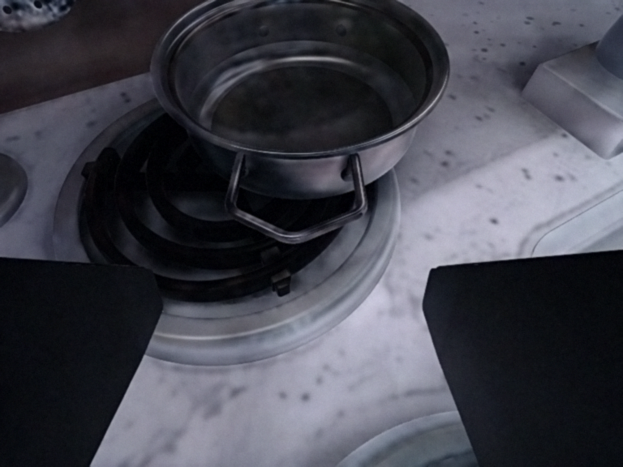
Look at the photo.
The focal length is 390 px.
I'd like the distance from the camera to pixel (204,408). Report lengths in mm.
117 mm.
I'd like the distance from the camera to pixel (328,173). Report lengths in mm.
120 mm.
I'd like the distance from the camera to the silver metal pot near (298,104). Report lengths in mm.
162 mm.
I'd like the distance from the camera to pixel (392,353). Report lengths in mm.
126 mm.
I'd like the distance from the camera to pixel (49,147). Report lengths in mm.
177 mm.
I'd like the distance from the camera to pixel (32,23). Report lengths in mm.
132 mm.
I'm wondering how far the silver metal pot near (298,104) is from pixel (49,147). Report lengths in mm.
116 mm.
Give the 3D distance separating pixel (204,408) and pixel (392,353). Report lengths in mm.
60 mm.
